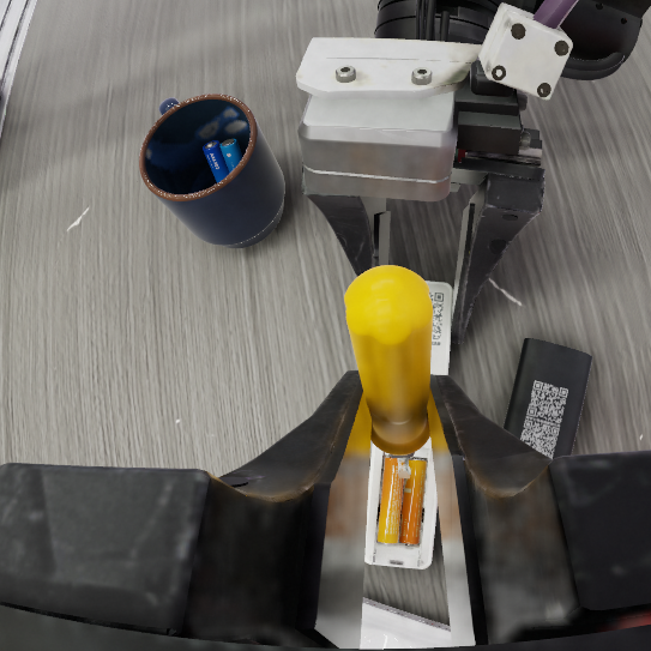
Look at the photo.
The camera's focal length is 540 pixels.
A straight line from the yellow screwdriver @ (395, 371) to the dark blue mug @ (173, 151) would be 23.5 centimetres long.
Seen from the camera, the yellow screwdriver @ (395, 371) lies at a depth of 10.2 centimetres.
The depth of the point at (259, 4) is 38.1 centimetres.
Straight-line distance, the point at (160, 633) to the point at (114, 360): 31.9 centimetres.
